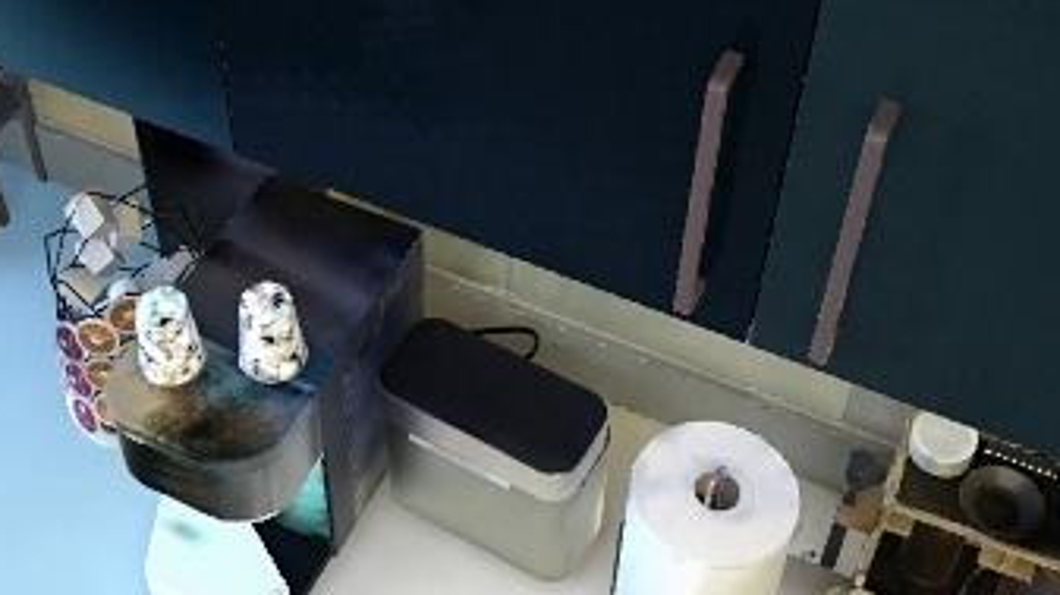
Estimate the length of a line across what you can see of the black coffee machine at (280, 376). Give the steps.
Real span: about 35.2 cm
Edge pixels: (193, 509), (387, 217)
Span in the image = sqrt((387 - 193)^2 + (509 - 217)^2) = 351 px
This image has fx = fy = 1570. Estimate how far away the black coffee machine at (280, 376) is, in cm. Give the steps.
Depth = focal length * real span / span in the image = 1570 * 35.2 / 351 = 157.4 cm
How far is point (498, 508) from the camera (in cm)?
164.7
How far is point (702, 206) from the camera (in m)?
1.040
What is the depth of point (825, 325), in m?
1.061
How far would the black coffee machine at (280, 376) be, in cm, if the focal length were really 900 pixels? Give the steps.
Depth = focal length * real span / span in the image = 900 * 35.2 / 351 = 90.3 cm
